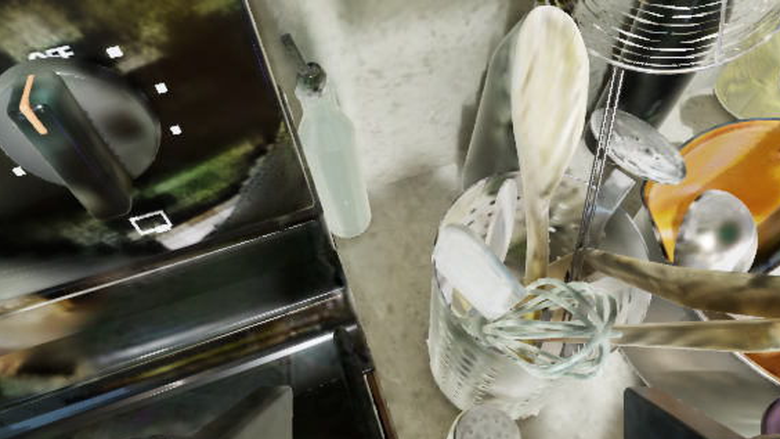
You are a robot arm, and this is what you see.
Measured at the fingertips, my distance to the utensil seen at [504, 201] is 18.0 cm.
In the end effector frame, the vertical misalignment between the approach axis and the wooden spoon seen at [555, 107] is 10.8 cm up.
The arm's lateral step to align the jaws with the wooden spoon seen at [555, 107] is 4.7 cm right.
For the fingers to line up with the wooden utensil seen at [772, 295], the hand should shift 10.2 cm right.
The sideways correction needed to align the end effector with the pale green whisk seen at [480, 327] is 2.1 cm right.
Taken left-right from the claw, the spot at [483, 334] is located 2.2 cm right.
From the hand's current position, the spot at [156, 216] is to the left.
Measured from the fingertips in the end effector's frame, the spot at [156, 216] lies 13.6 cm left, 6.1 cm up and 10.5 cm forward.
